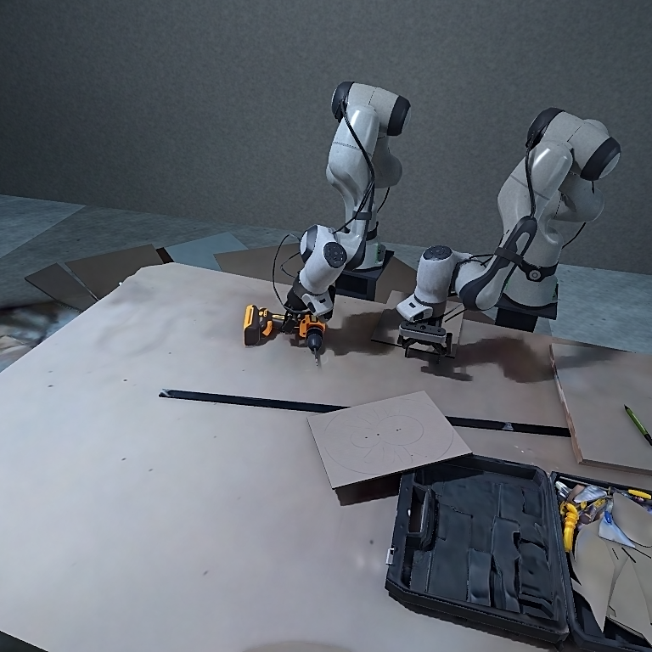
**Verify: the flat pointed cutout at column 596, row 591 has smaller depth from the camera than the cordless drill at column 258, row 328.**
yep

**Verify: the plain beige board at column 609, row 423 has smaller depth from the camera than the screwdriver at column 635, row 494.**
nope

**Verify: the long black strip at column 234, row 399 has smaller depth from the camera than the point at column 331, row 531.**
nope

**Verify: the point at column 313, row 244 has smaller depth from the camera than the flat rounded cutout at column 636, row 526.**
nope

**Verify: the point at column 477, row 427 has smaller depth from the camera than the point at column 368, row 323.**
yep

**Verify: the point at column 417, row 316 has smaller depth from the camera than the point at column 272, row 505.**
nope

